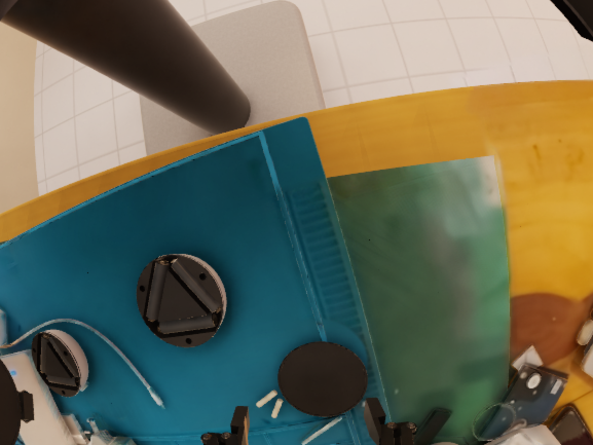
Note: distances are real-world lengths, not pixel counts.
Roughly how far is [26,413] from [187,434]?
16.6 cm

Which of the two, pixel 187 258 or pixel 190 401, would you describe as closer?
pixel 187 258

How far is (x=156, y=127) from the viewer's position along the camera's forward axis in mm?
782

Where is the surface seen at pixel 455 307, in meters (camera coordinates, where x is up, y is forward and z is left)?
(-0.062, 0.218, -0.116)

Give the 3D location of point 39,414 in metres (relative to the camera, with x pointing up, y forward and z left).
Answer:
(-0.207, 0.239, 0.277)

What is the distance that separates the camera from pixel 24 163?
103.5cm

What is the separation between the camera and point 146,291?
21.1cm

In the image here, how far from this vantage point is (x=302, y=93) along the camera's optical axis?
0.741 m

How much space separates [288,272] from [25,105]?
60.24 inches

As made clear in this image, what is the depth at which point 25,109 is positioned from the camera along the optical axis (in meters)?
1.043

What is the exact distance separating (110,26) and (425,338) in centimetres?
39.4

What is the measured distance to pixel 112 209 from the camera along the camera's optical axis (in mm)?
238

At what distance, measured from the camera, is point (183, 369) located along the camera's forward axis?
23.9 cm

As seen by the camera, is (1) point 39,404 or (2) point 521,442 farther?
(1) point 39,404

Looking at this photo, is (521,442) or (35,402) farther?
(35,402)

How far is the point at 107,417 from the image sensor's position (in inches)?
9.95

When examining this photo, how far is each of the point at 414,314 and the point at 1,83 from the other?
62.58 inches
